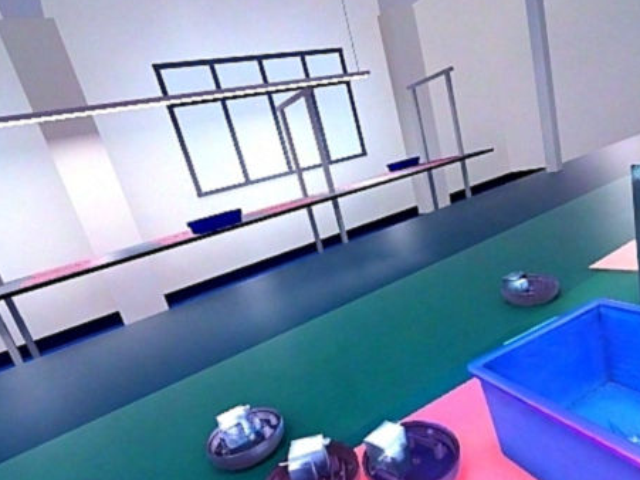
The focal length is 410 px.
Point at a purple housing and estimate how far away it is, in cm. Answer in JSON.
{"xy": [512, 288], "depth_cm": 50.0}
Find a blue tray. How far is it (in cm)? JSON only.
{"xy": [565, 381], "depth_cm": 28.8}
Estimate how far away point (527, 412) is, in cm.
22.4
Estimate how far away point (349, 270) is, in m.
0.849
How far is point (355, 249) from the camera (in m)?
1.046
